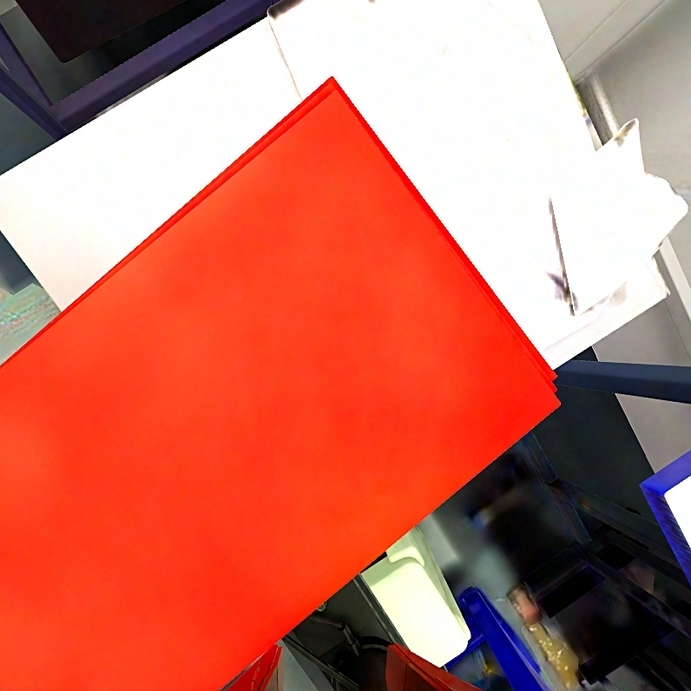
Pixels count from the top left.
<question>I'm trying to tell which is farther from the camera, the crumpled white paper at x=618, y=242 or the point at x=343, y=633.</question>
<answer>the crumpled white paper at x=618, y=242</answer>
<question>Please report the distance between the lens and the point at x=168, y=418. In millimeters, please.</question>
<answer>~174 mm</answer>
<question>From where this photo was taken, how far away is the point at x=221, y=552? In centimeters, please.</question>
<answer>~17.9 cm</answer>
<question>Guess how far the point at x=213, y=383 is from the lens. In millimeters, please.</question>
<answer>~179 mm</answer>
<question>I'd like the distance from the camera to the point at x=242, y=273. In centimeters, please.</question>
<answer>~18.3 cm</answer>
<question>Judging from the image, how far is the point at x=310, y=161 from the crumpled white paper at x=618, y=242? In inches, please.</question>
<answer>~15.5 in</answer>
